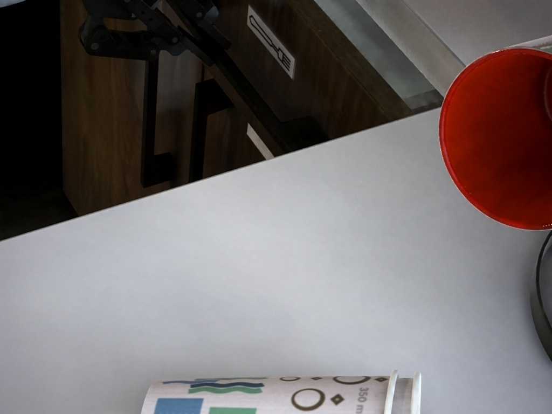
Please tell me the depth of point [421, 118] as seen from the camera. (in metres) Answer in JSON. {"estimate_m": 0.903}
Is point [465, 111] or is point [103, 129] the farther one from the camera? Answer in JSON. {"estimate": "point [103, 129]"}
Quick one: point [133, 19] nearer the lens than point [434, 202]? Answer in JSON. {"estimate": false}
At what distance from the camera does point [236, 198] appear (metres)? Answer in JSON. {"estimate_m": 0.836}
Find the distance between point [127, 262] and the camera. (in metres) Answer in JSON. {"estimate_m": 0.791}
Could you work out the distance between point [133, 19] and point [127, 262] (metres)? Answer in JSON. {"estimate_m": 0.335}
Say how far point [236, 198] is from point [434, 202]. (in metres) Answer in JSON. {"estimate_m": 0.119}
